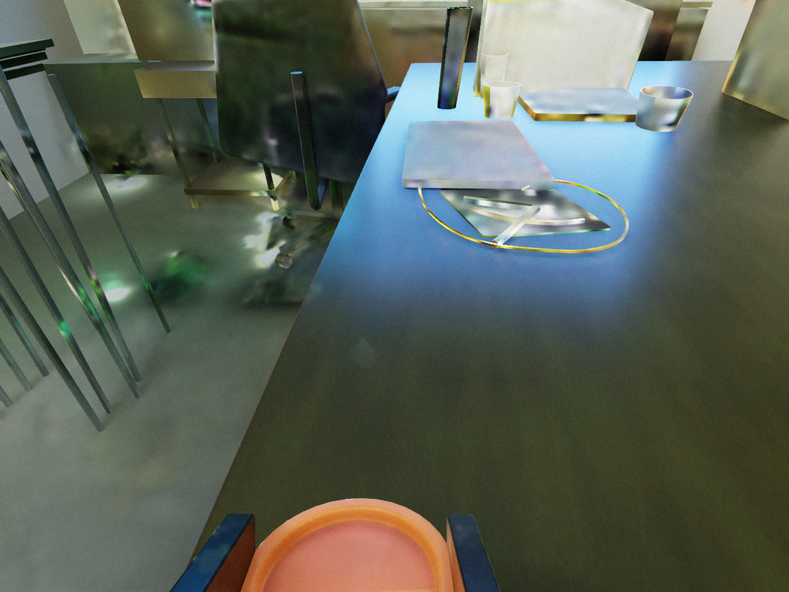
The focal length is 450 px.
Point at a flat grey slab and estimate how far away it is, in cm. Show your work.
Location: (478, 165)
Endpoints: (405, 153), (538, 155)
Span in pixels = sqrt((538 - 405)**2 + (155 - 153)**2) = 133 px
Physical span ~ 20.7 cm
Distance = focal length * physical span / span in pixels = 450 * 20.7 / 133 = 70.0 cm
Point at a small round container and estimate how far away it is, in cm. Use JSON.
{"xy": [674, 102], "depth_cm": 79.3}
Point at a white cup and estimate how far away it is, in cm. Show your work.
Location: (501, 97)
Endpoints: (502, 80), (502, 119)
Span in pixels = 119 - 80 = 39 px
Physical span ~ 8.3 cm
Distance = focal length * physical span / span in pixels = 450 * 8.3 / 39 = 95.8 cm
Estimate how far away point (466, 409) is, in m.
0.323
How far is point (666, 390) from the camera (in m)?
0.334
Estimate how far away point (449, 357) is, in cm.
36.6
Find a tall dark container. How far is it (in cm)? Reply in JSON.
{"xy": [452, 73], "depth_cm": 93.5}
